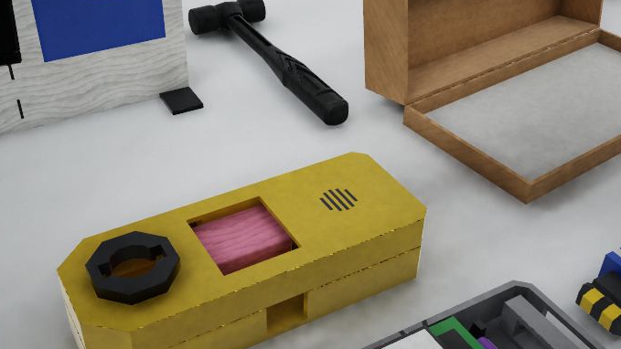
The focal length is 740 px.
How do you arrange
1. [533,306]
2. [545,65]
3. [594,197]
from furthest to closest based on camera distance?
[545,65], [594,197], [533,306]

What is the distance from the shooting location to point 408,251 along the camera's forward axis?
1.335ft

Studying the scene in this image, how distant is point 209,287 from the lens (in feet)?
1.160

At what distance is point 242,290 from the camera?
0.354 meters

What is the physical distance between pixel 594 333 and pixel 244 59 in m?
0.366

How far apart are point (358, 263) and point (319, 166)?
7.1 cm

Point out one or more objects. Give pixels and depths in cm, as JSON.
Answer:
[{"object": "black hammer", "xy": [317, 100], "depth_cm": 54.7}, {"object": "cover", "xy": [175, 304], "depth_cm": 34.4}]

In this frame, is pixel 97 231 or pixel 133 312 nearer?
pixel 133 312

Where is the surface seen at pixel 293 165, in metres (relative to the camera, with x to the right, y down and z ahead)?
(-0.012, -0.006, 0.511)

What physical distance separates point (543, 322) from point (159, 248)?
7.64 inches

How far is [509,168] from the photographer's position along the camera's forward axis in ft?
1.660

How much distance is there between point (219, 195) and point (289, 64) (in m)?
0.205

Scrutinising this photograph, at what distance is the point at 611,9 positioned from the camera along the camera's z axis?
0.734 meters

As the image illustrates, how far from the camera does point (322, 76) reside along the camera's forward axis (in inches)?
24.16

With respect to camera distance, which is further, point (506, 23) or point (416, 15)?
point (506, 23)

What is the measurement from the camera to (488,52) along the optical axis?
0.619 meters

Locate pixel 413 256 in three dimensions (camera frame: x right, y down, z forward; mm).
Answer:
(57, 45, 412)

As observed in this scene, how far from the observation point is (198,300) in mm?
347
